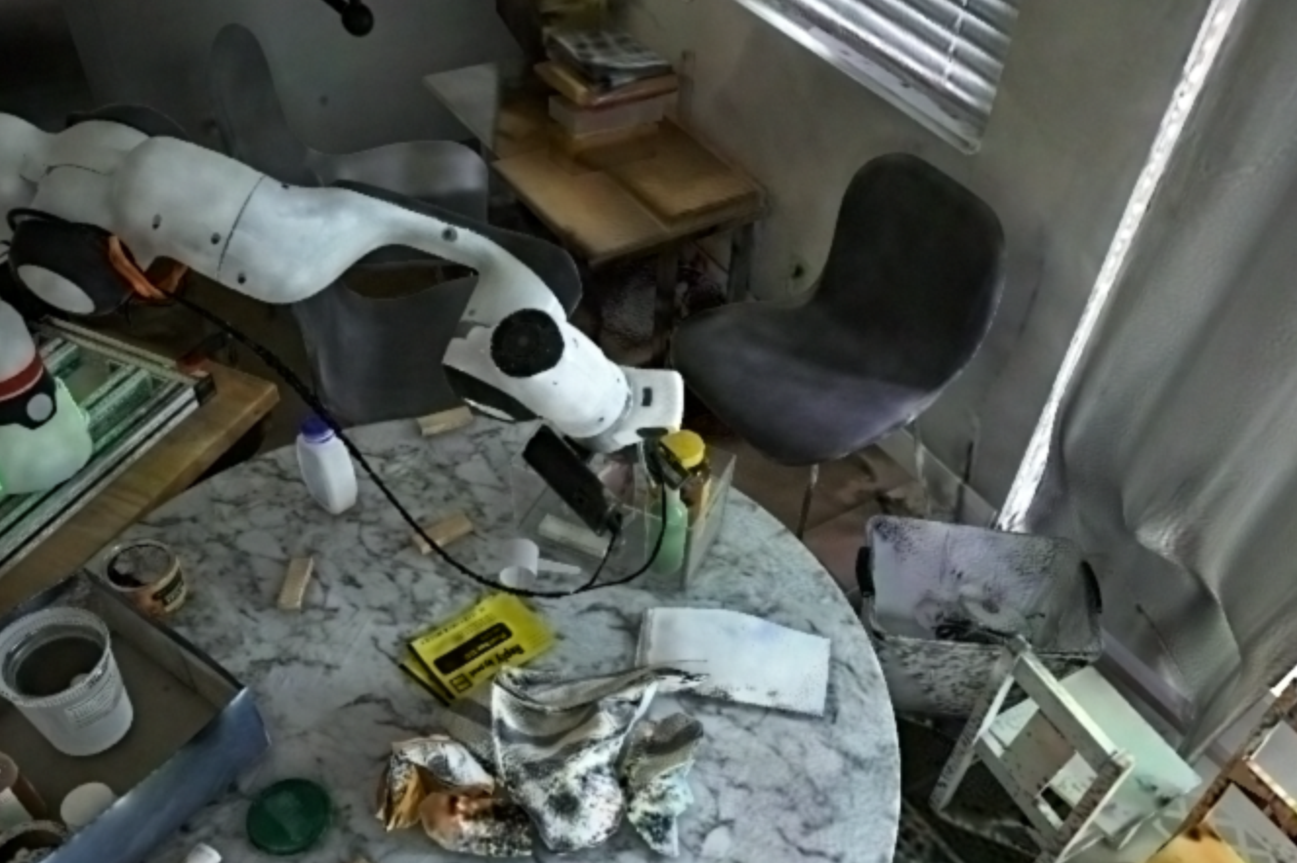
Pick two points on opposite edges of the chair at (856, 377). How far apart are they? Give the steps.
Physical span ≈ 58.4 cm
Edge pixels: (763, 458), (1005, 248)
Apparent span = √((1005 - 763)² + (458 - 248)²) = 320 px
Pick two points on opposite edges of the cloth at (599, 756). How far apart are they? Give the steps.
Physical span ≈ 24.5 cm
Edge pixels: (469, 752), (695, 759)
Apparent span = √((695 - 469)² + (759 - 752)²) = 226 px
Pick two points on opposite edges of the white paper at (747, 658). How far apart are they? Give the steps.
Physical span ≈ 23.6 cm
Edge pixels: (638, 638), (827, 673)
Apparent span = √((827 - 638)² + (673 - 638)²) = 192 px
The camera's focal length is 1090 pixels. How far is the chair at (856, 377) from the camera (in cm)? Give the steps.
Depth = focal length · physical span / apparent span = 1090 · 58.4 / 320 = 198.9 cm
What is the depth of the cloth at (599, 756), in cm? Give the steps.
Depth = focal length · physical span / apparent span = 1090 · 24.5 / 226 = 118.2 cm
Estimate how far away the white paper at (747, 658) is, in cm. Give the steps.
Depth = focal length · physical span / apparent span = 1090 · 23.6 / 192 = 134.0 cm
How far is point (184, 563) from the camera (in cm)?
137.5
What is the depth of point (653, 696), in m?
1.301
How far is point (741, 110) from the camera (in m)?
2.685
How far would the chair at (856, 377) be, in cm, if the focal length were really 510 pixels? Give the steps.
Depth = focal length · physical span / apparent span = 510 · 58.4 / 320 = 93.1 cm
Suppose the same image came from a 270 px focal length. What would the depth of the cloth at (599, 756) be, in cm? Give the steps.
Depth = focal length · physical span / apparent span = 270 · 24.5 / 226 = 29.3 cm
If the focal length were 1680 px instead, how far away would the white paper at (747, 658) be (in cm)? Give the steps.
Depth = focal length · physical span / apparent span = 1680 · 23.6 / 192 = 206.5 cm
